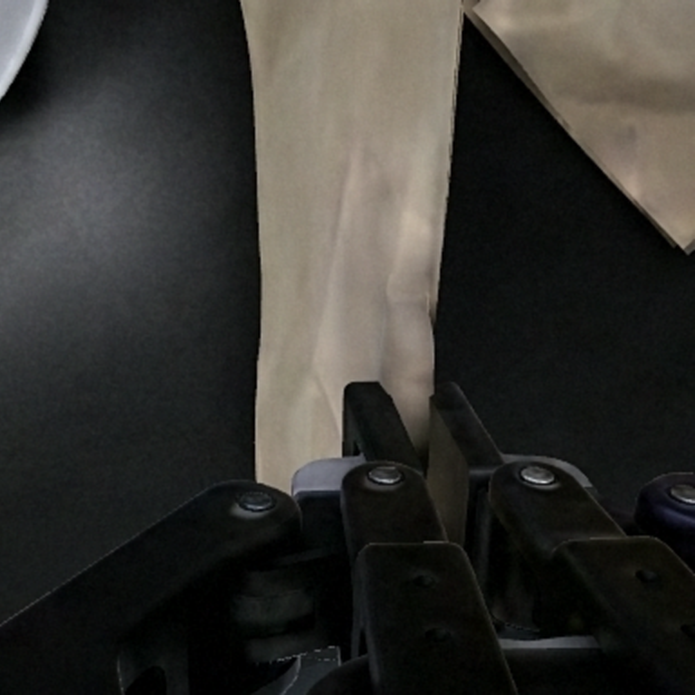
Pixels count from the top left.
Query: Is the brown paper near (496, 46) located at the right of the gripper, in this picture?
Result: Yes.
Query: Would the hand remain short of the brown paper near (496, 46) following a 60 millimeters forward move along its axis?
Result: Yes.
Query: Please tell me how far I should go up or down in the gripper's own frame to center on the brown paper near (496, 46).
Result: 66 millimeters up.
